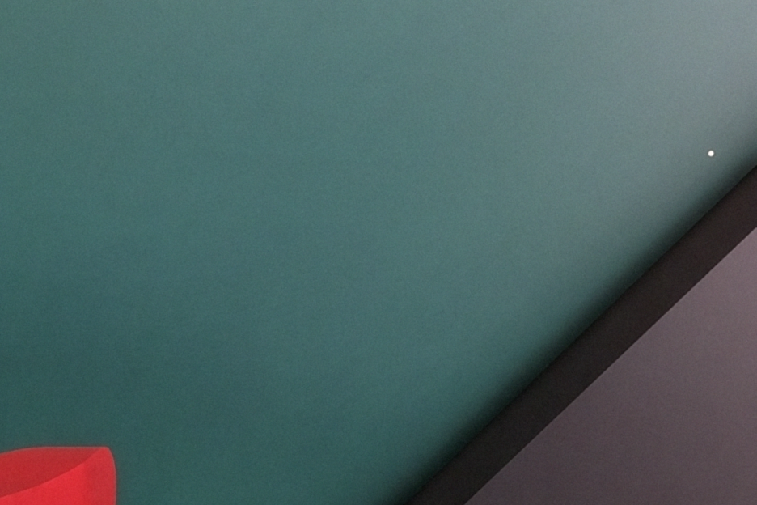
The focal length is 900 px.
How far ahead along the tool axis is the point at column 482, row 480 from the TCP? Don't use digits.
Two inches
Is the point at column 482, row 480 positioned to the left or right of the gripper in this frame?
Right
